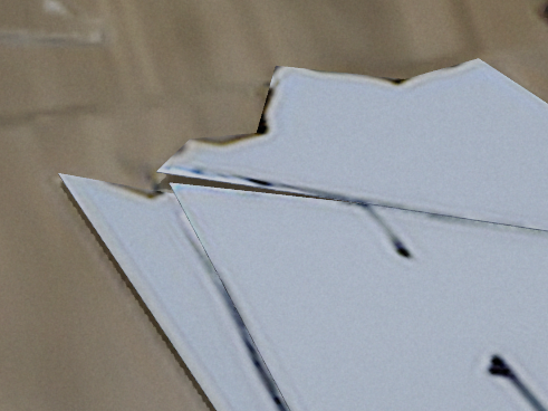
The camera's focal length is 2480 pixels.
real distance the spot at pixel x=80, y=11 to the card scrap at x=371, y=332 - 10.0cm
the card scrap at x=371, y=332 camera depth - 42.0cm
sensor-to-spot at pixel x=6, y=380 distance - 41.0cm
